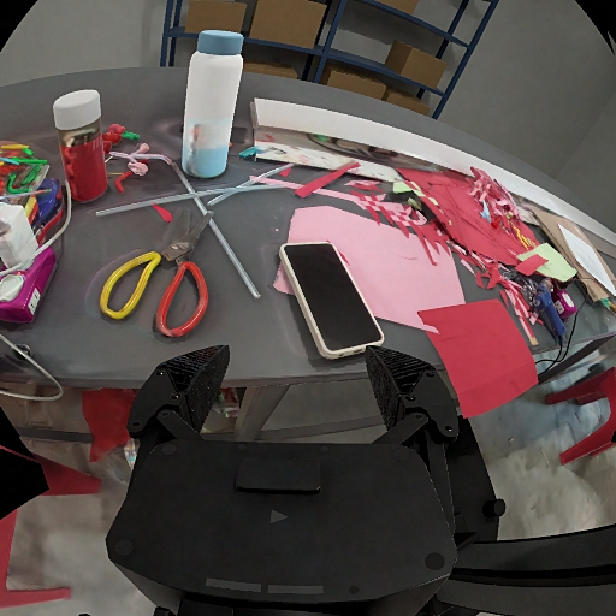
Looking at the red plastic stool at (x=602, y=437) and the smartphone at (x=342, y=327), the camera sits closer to the smartphone.
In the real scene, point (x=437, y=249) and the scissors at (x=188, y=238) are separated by 41.4 cm, point to point.
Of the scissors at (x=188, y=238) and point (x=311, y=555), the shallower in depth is point (x=311, y=555).
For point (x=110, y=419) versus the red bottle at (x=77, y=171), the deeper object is point (x=110, y=419).
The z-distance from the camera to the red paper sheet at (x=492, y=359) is 41.7 cm.
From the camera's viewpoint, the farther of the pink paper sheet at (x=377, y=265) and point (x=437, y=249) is point (x=437, y=249).
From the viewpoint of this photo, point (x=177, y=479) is 7.0 cm away.
